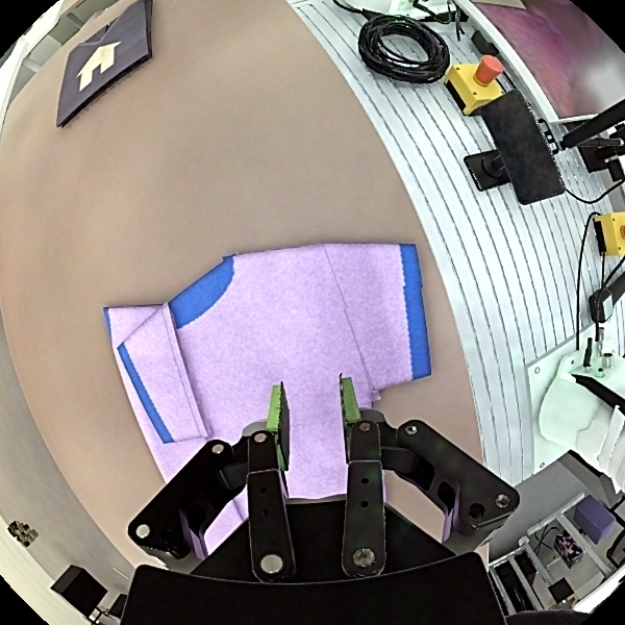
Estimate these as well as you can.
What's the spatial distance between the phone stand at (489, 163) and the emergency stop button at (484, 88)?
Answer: Just about 0.123 metres.
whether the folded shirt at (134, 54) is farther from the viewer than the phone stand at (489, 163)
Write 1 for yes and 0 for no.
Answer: 0
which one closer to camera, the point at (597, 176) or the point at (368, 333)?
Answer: Closer: the point at (368, 333)
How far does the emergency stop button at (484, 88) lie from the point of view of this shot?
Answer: The depth is 0.262 metres.
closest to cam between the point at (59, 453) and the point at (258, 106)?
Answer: The point at (258, 106) is closest.
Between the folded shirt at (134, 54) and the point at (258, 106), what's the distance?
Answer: Roughly 0.217 metres.
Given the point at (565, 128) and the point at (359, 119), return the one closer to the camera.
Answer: The point at (359, 119), I think.
